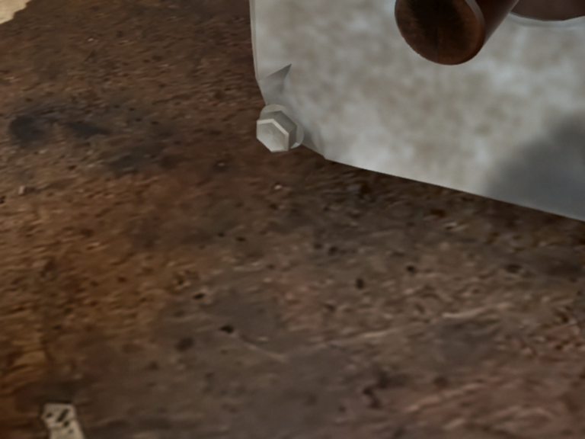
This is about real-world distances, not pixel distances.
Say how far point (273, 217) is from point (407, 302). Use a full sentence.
The real-world distance between point (273, 217) and point (407, 302) is approximately 5.6 centimeters.
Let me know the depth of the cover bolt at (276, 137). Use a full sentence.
The distance between the lens and the cover bolt at (276, 137) is 31.4 centimeters.
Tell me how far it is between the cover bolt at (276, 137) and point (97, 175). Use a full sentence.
The real-world distance between the cover bolt at (276, 137) and point (97, 175) is approximately 7.0 centimeters.
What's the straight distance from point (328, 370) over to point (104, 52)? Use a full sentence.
In the real scene, point (328, 370) and point (104, 52) are separated by 19.6 centimeters, point to point.
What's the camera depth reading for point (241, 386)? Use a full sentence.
Seen from the camera, point (241, 386) lies at a depth of 27.1 centimeters.
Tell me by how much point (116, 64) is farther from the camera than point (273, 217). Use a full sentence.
Seen from the camera, point (116, 64) lies further off than point (273, 217) by about 8.3 centimeters.
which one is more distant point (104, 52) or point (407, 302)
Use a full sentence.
Ranking point (104, 52) and point (407, 302) by depth, the farther comes out as point (104, 52).
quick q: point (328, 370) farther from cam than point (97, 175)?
No.
